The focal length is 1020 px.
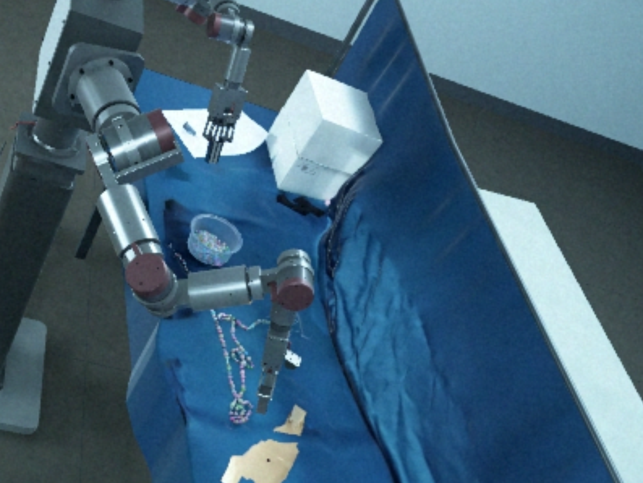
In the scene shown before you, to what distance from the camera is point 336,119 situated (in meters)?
2.856

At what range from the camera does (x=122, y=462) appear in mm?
2912

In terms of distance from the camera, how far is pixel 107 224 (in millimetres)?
1855

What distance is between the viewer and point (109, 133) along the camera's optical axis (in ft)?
6.269

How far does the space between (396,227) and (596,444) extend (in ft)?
2.887

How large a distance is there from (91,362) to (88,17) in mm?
1372

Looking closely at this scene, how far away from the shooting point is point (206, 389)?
7.326 feet

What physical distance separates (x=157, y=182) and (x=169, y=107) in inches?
14.90

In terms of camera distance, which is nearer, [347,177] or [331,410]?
[331,410]

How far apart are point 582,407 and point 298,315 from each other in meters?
0.845

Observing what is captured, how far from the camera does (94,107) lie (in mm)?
1979

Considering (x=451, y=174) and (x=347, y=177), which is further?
(x=347, y=177)

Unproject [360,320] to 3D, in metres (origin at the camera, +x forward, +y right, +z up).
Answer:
(2.542, 0.096, -0.196)

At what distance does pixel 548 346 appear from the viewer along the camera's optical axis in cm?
204.6

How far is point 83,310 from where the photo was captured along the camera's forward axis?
328.7 cm

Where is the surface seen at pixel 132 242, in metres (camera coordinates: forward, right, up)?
(1.816, -0.341, -0.001)
